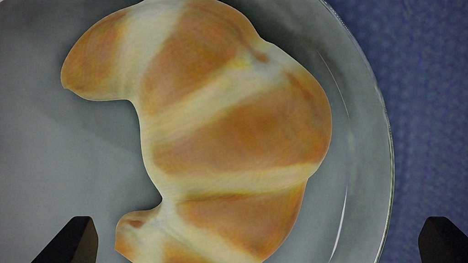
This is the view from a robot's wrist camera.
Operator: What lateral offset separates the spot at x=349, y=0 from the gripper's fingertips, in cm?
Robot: right 3.8 cm
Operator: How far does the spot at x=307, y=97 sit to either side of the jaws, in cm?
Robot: right 1.7 cm
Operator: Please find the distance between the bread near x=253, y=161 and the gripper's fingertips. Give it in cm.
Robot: approximately 2.7 cm
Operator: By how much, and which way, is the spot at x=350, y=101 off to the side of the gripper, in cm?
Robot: right 3.8 cm
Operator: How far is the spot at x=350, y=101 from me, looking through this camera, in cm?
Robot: approximately 16.6 cm
